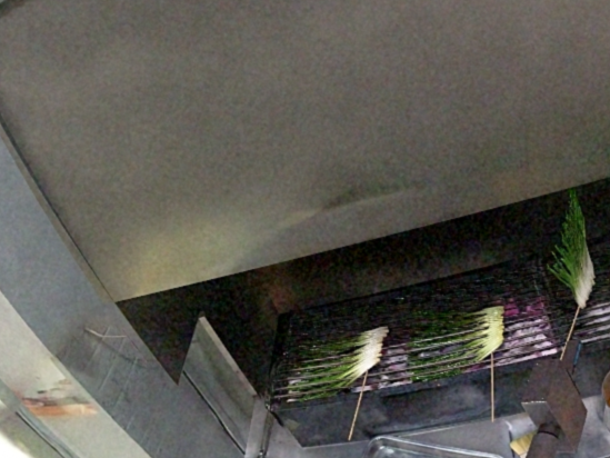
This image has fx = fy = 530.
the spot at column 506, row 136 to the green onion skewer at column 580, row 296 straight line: 16.6 inches
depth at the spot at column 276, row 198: 28.3 inches
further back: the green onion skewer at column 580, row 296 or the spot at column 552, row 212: The spot at column 552, row 212
